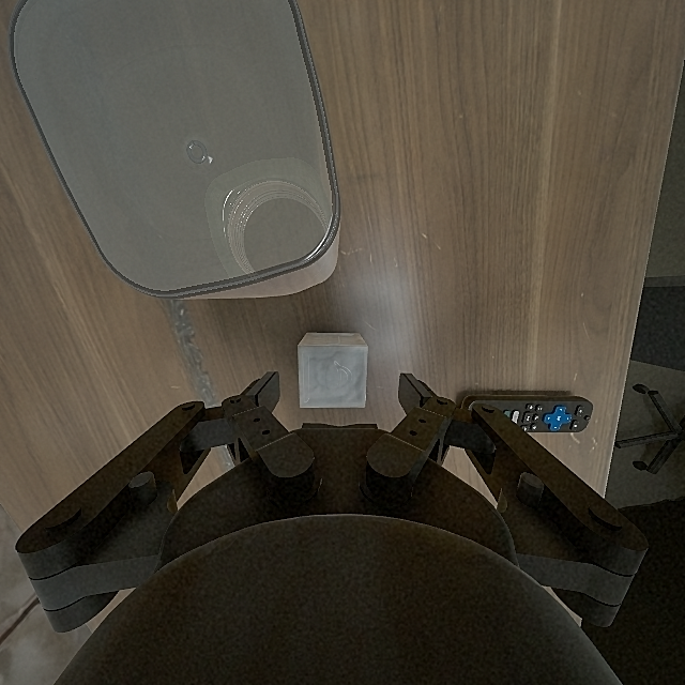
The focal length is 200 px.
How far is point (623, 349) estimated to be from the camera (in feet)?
0.738

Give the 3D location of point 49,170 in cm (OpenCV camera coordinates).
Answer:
(-24.0, -14.1, 16.6)

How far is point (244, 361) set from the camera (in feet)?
0.689

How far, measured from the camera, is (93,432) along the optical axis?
22.1 centimetres

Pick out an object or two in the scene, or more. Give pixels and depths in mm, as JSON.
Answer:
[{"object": "white cube", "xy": [343, 362], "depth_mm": 159}, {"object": "clear plastic jar", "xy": [143, 93], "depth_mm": 61}]

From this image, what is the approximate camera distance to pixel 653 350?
1.203 ft

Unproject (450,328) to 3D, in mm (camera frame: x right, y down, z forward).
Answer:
(112, -15, 211)

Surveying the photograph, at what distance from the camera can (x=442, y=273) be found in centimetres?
19.8

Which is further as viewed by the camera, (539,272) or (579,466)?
(579,466)

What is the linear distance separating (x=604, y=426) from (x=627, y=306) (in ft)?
0.476

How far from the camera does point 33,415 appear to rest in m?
0.214

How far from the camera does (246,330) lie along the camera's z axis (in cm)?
20.3

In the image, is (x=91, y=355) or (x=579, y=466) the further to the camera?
(x=579, y=466)

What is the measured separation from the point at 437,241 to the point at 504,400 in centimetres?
17.6

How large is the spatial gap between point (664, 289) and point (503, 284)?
0.408 meters

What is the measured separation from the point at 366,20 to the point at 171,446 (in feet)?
0.991

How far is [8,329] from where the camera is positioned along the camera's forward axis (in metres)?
0.193
